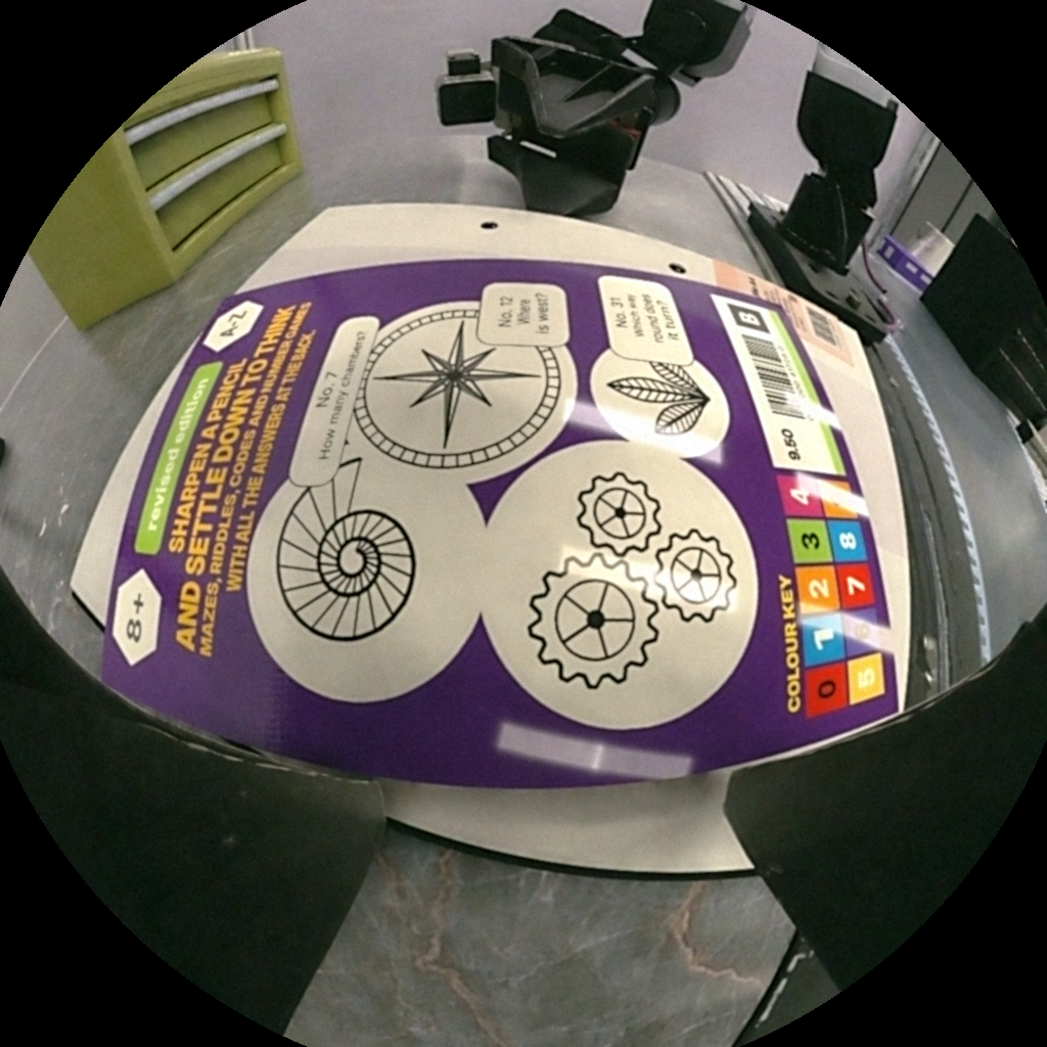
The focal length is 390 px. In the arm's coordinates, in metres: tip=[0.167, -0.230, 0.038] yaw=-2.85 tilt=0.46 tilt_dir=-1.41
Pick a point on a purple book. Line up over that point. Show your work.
Purple book: pixel (566, 436)
Going straight down, the gripper lands at: (555, 776)
Offset right in the image ~ 0.000 m
Offset up in the image ~ 0.067 m
Image right, in the arm's axes = (cos(yaw), sin(yaw)) = (cos(-2.85), sin(-2.85)) = (-0.958, -0.287)
Image up, in the arm's axes = (-sin(yaw), cos(yaw)) = (0.287, -0.958)
Move = offset right * image right + offset up * image up = 0.000 * (-0.958, -0.287) + 0.067 * (0.287, -0.958) = (0.019, -0.064) m
New position = tip + move = (0.167, -0.230) + (0.019, -0.064) = (0.186, -0.294) m
Length of the move = sqrt(0.019**2 + (-0.064)**2) = 0.067 m
Lined up before the move (within 0.02 m)? 0.067 >= 0.02, so no
